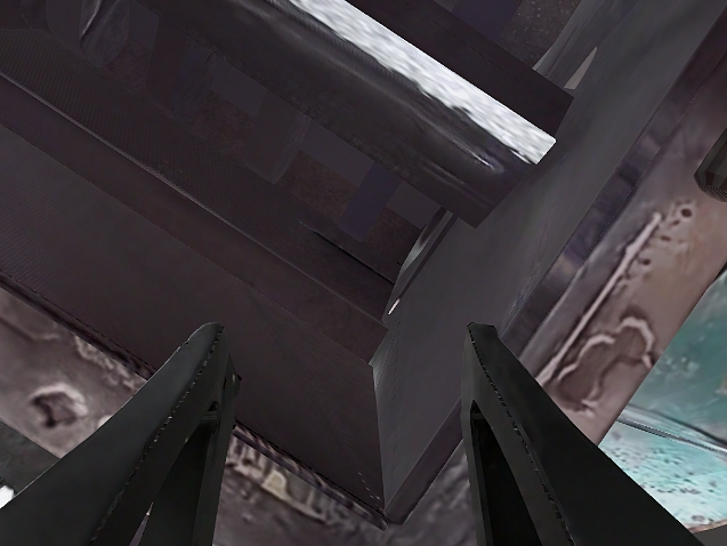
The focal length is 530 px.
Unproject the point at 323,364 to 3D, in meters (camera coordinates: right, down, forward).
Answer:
(-0.029, 0.067, 0.387)

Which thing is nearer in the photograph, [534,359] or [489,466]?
[489,466]

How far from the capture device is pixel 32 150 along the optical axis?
1.501 ft

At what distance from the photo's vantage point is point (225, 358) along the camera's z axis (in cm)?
10.0

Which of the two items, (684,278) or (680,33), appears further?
(680,33)

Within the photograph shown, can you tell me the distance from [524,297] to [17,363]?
0.695ft

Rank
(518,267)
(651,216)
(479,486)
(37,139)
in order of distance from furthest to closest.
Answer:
1. (37,139)
2. (518,267)
3. (651,216)
4. (479,486)

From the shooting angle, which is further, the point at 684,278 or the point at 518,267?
the point at 518,267

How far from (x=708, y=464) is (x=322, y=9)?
375 mm

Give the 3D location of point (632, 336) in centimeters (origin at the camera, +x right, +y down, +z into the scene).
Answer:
(10.9, 2.6, 21.5)

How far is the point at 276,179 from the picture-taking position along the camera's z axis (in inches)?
26.83

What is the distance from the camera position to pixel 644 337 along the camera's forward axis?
0.706 feet

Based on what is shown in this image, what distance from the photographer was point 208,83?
26.59 inches

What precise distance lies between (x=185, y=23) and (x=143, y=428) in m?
0.37

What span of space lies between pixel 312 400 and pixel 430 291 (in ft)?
0.66

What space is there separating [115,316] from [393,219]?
0.57 m

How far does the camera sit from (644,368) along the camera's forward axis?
21.6 centimetres

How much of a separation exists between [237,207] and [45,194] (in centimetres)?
28.4

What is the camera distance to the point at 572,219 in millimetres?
240

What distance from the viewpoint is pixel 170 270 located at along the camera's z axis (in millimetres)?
370

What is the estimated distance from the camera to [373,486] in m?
0.24

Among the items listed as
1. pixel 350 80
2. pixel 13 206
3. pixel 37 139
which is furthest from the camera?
pixel 37 139

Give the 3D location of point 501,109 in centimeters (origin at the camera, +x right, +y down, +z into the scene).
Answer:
(8.1, -9.6, 31.0)
